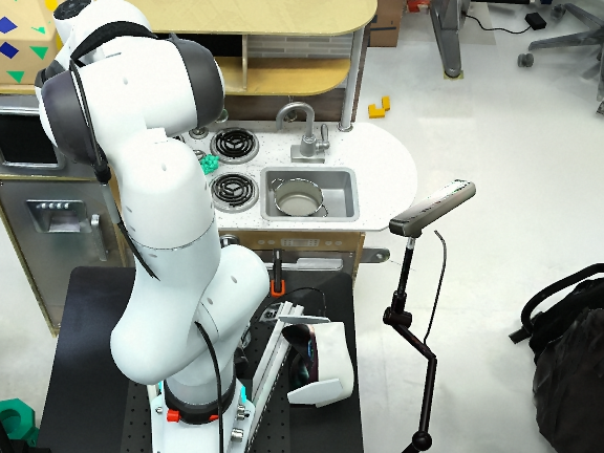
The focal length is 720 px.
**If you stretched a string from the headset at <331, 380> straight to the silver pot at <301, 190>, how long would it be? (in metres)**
0.80m

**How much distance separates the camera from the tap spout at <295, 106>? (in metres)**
1.79m

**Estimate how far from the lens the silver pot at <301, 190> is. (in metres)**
1.93m

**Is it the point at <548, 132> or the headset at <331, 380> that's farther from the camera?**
the point at <548, 132>

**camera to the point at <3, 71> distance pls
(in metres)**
1.38m

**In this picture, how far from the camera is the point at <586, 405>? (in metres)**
1.91m

